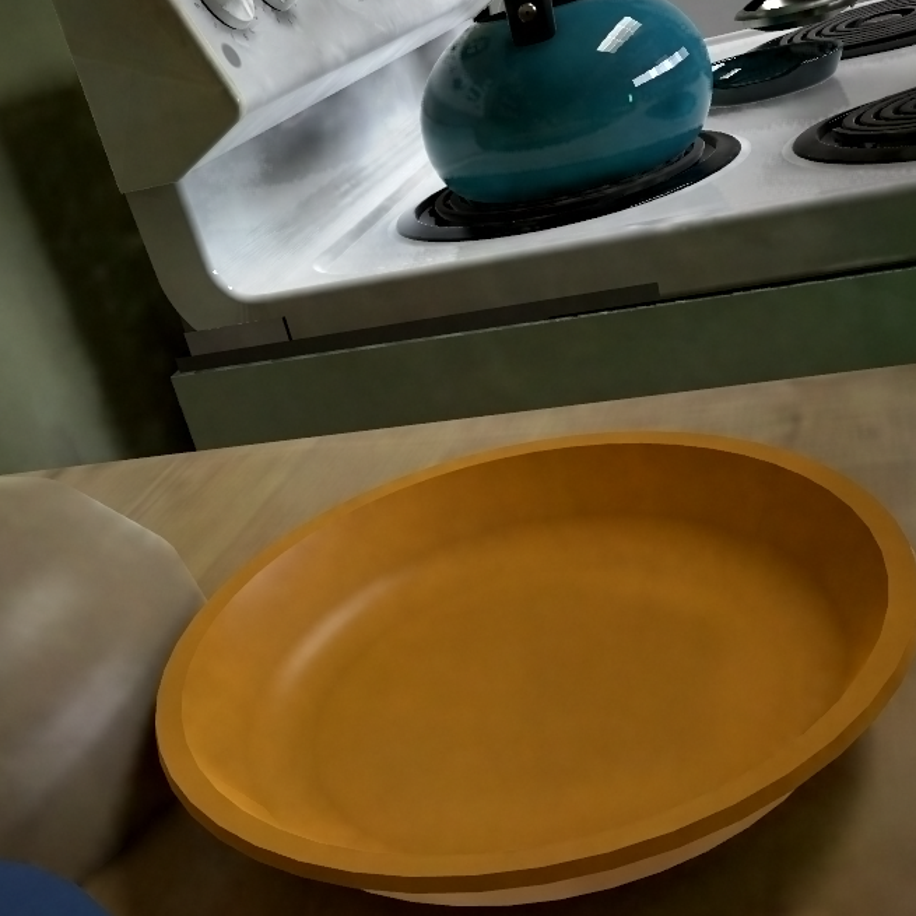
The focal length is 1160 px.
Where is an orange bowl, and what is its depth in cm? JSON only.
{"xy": [428, 733], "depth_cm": 28.6}
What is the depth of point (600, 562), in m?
0.338
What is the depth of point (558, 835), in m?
0.244
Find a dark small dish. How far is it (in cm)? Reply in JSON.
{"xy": [746, 79], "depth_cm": 98.8}
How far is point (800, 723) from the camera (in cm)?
24.8
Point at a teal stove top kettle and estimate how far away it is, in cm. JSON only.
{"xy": [585, 70], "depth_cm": 70.3}
